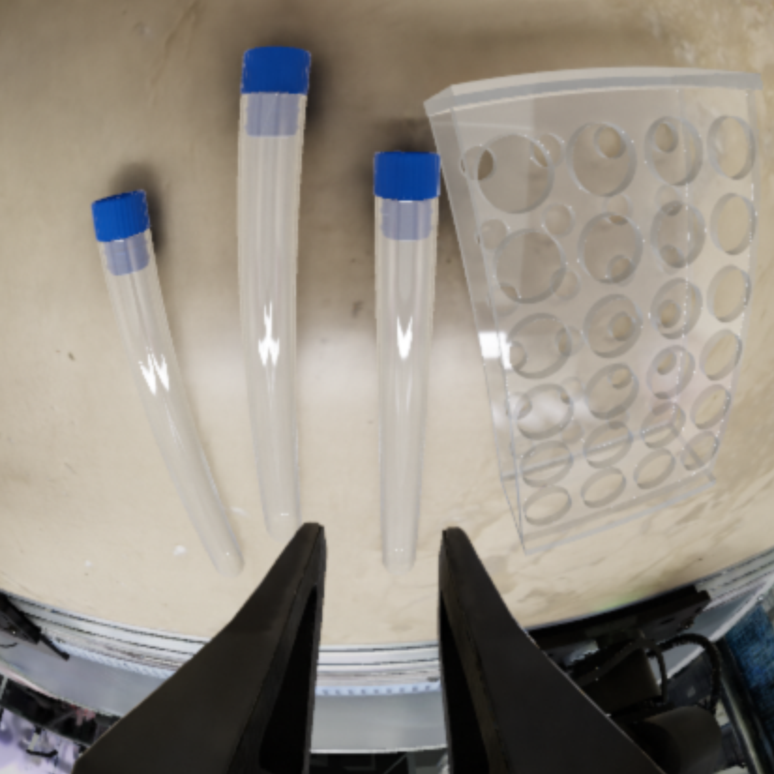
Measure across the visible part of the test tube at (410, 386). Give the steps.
Physical size ≈ 1.4 cm
Endpoints: (378, 386), (429, 386)
Size in the image = 429 - 378 = 51 px
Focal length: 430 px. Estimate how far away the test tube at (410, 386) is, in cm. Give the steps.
Distance from the camera = focal length · physical size / size in the image = 430 · 1.4 / 51 = 11.8 cm
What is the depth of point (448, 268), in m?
0.114
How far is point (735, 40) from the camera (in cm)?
7.5
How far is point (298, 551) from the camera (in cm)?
8.2
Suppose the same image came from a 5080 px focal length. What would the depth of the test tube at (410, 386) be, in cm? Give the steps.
Distance from the camera = focal length · physical size / size in the image = 5080 · 1.4 / 51 = 139.5 cm
